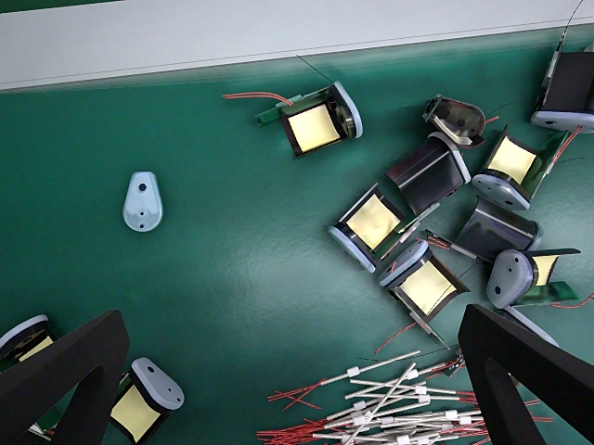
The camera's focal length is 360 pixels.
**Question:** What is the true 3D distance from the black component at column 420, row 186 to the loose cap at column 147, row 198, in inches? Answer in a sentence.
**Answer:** The actual distance between the black component at column 420, row 186 and the loose cap at column 147, row 198 is close to 6.3 inches.

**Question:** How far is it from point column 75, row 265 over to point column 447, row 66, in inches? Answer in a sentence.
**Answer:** Measured in 3D, the distance from point column 75, row 265 to point column 447, row 66 is 10.3 inches.

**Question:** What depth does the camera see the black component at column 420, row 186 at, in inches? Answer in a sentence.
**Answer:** From the lens, the black component at column 420, row 186 is about 8.1 inches away.

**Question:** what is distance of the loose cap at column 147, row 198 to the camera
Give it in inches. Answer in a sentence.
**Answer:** The distance between the camera and the loose cap at column 147, row 198 comes out to 8.5 inches.

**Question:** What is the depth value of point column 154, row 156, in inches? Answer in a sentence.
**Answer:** The camera is separated from point column 154, row 156 by 8.8 inches.

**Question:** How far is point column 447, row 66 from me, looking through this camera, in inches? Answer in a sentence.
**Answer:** From the lens, point column 447, row 66 is about 9.1 inches away.

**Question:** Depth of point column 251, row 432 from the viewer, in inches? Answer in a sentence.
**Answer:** Relative to the camera, point column 251, row 432 sits at a depth of 8.4 inches.

